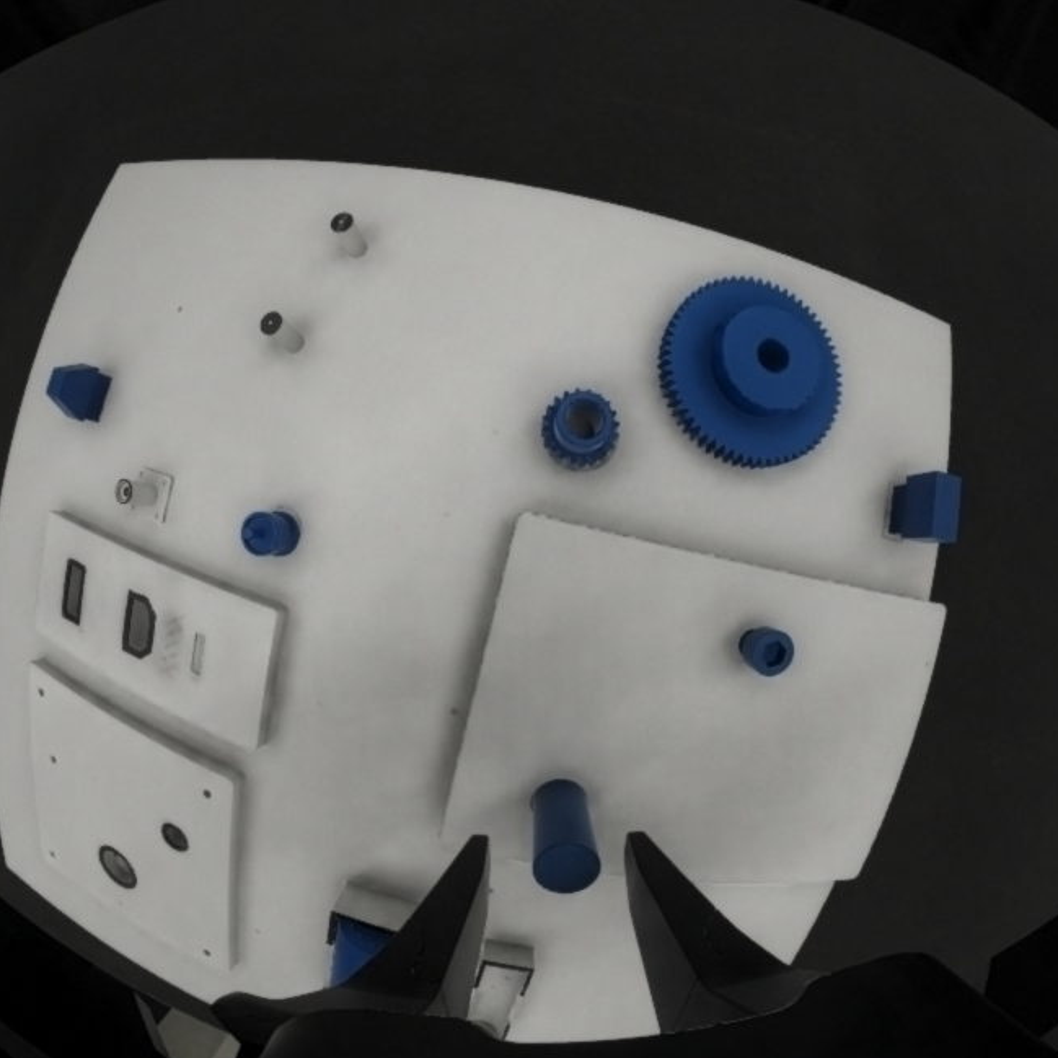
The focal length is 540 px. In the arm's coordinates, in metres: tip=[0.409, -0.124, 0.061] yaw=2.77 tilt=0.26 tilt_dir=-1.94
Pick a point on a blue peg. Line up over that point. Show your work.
Blue peg: at (566, 802)
Where the gripper would land: (552, 783)
Error right in the image ≈ 0.002 m
Error up in the image ≈ 0.008 m (as if seen from straight overhead; perspective puts the point's pixel below the landing spot)
Image right, in the arm's axes = (cos(yaw), sin(yaw)) = (cos(2.77), sin(2.77)) = (-0.932, 0.363)
Image up, in the arm's axes = (-sin(yaw), cos(yaw)) = (-0.363, -0.932)
Move = error right × image right + error up × image up = 0.002 × (-0.932, 0.363) + 0.008 × (-0.363, -0.932) = (-0.005, -0.007) m
Goal = tip + move = (0.409, -0.124) + (-0.005, -0.007) = (0.404, -0.131) m
Distance to move = √((-0.005)² + (-0.007)²) = 0.009 m
Lined up before the move (within 0.02 m)? 0.009 < 0.02, so yes
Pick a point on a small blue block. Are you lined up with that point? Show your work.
Small blue block: at (74, 385)
Where the gripper would land: (552, 783)
Error right in the image ≈ -0.173 m
Error up in the image ≈ 0.128 m
Image right, in the arm's axes = (cos(yaw), sin(yaw)) = (cos(2.77), sin(2.77)) = (-0.932, 0.363)
Image up, in the arm's axes = (-sin(yaw), cos(yaw)) = (-0.363, -0.932)
Move = error right × image right + error up × image up = -0.173 × (-0.932, 0.363) + 0.128 × (-0.363, -0.932) = (0.115, -0.182) m
Goal = tip + move = (0.409, -0.124) + (0.115, -0.182) = (0.524, -0.306) m
Distance to move = √(0.115² + (-0.182)²) = 0.215 m
Lined up (within 0.02 m)? 0.215 ≥ 0.02, so no
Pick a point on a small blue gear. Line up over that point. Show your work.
Small blue gear: at (592, 401)
Where the gripper would land: (552, 783)
Error right in the image ≈ 0.010 m
Error up in the image ≈ 0.115 m
Image right, in the arm's axes = (cos(yaw), sin(yaw)) = (cos(2.77), sin(2.77)) = (-0.932, 0.363)
Image up, in the arm's axes = (-sin(yaw), cos(yaw)) = (-0.363, -0.932)
Move = error right × image right + error up × image up = 0.010 × (-0.932, 0.363) + 0.115 × (-0.363, -0.932) = (-0.051, -0.104) m
Goal = tip + move = (0.409, -0.124) + (-0.051, -0.104) = (0.358, -0.228) m
Distance to move = √((-0.051)² + (-0.104)²) = 0.116 m
Lined up before the move (within 0.02 m)? 0.116 ≥ 0.02, so no
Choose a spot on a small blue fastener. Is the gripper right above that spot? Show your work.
Small blue fastener: at (767, 643)
Where the gripper would land: (552, 783)
Error right in the image ≈ 0.056 m
Error up in the image ≈ 0.050 m
Image right, in the arm's axes = (cos(yaw), sin(yaw)) = (cos(2.77), sin(2.77)) = (-0.932, 0.363)
Image up, in the arm's axes = (-sin(yaw), cos(yaw)) = (-0.363, -0.932)
Move = error right × image right + error up × image up = 0.056 × (-0.932, 0.363) + 0.050 × (-0.363, -0.932) = (-0.070, -0.026) m
Goal = tip + move = (0.409, -0.124) + (-0.070, -0.026) = (0.339, -0.150) m
Distance to move = √((-0.070)² + (-0.026)²) = 0.075 m
Lined up (within 0.02 m)? 0.075 ≥ 0.02, so no
